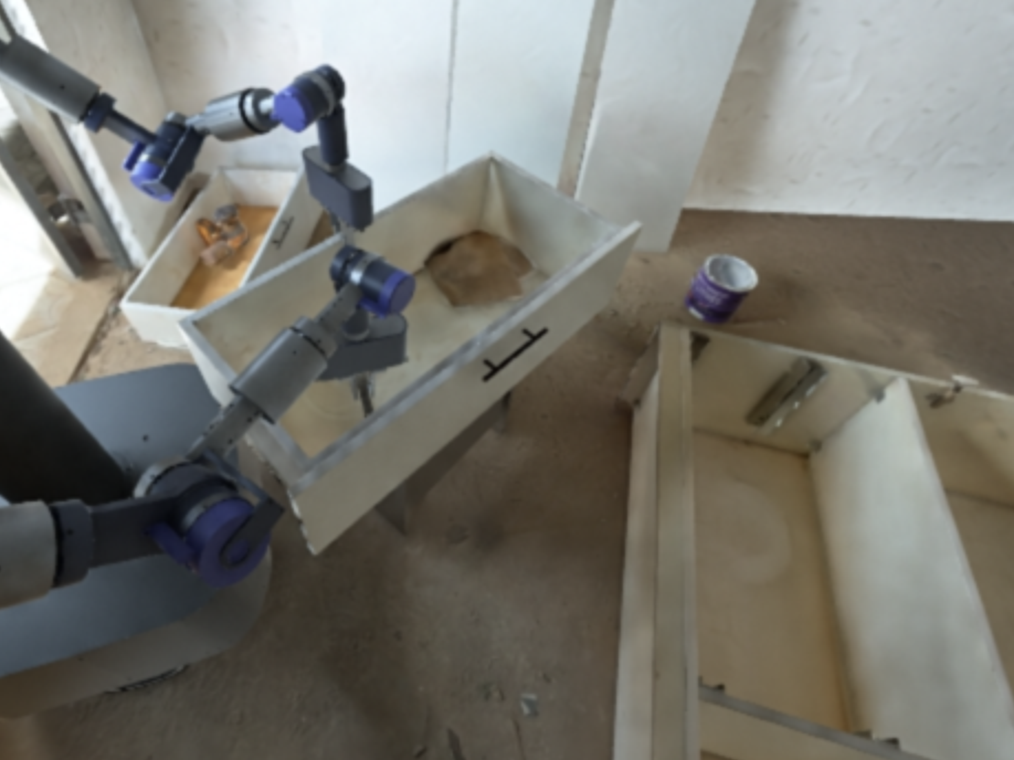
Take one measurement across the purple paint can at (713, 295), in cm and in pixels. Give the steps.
Physical size ≈ 24.8 cm
Edges: (698, 317), (739, 258)
Size in the image = √((739 − 698)² + (317 − 258)²) = 72 px
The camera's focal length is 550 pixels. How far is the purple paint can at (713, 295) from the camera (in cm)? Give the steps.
Distance = focal length × physical size / size in the image = 550 × 24.8 / 72 = 189.4 cm
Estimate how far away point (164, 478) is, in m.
0.565
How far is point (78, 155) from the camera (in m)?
1.684
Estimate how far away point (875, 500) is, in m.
1.319
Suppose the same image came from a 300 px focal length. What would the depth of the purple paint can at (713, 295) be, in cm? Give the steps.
Distance = focal length × physical size / size in the image = 300 × 24.8 / 72 = 103.3 cm
